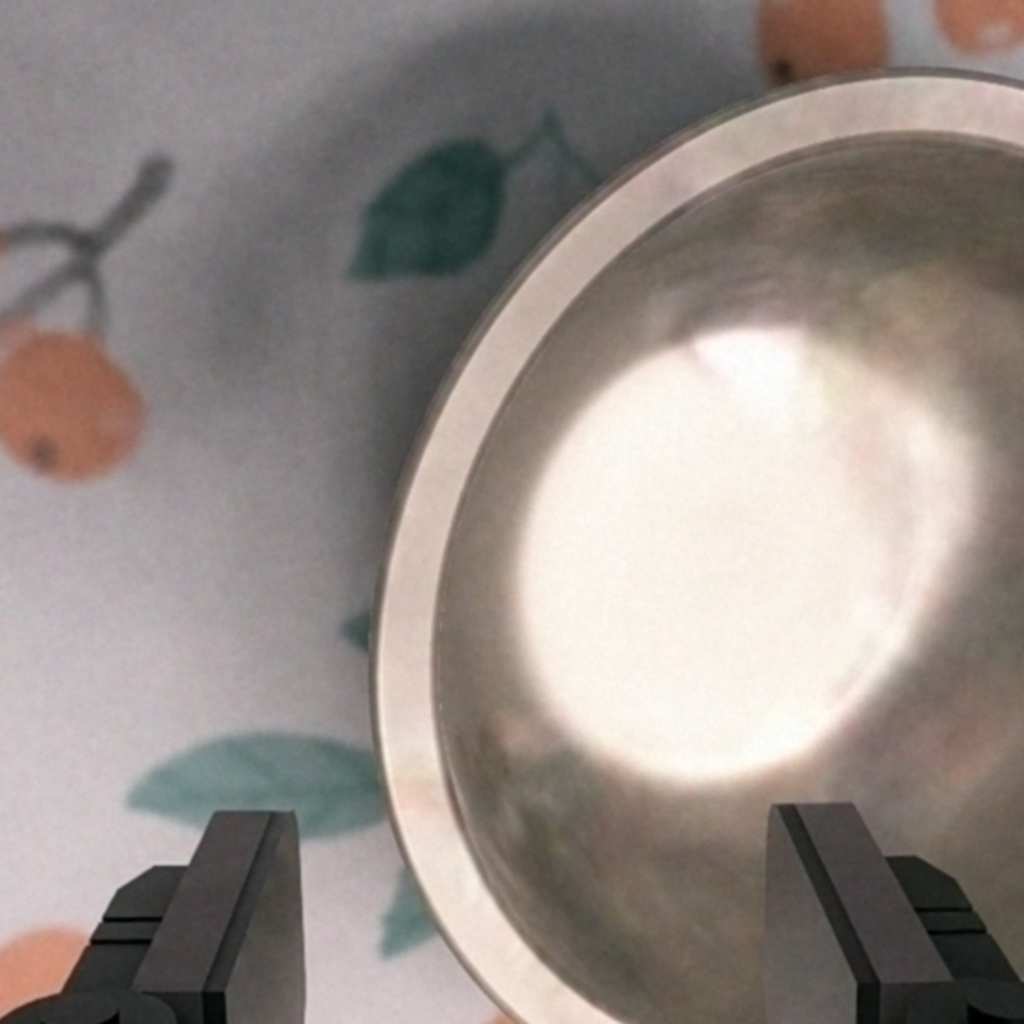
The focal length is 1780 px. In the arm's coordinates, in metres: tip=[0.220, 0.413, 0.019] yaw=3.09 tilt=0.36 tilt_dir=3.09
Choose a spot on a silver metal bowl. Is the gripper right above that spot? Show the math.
Silver metal bowl: pixel (825, 428)
Where the gripper would land: (269, 640)
Error right in the picture ≈ 0.085 m
Error up in the picture ≈ 0.023 m
Picture right, in the arm's axes = (cos(yaw), sin(yaw)) = (cos(3.09), sin(3.09)) = (-0.999, 0.052)
Picture up, in the arm's axes = (-sin(yaw), cos(yaw)) = (-0.052, -0.999)
Move = error right × picture right + error up × picture up = 0.085 × (-0.999, 0.052) + 0.023 × (-0.052, -0.999) = (-0.086, -0.019) m
Goal = tip + move = (0.220, 0.413) + (-0.086, -0.019) = (0.134, 0.394) m
Distance to move = √((-0.086)² + (-0.019)²) = 0.088 m
Lined up (within 0.02 m)? 0.088 ≥ 0.02, so no
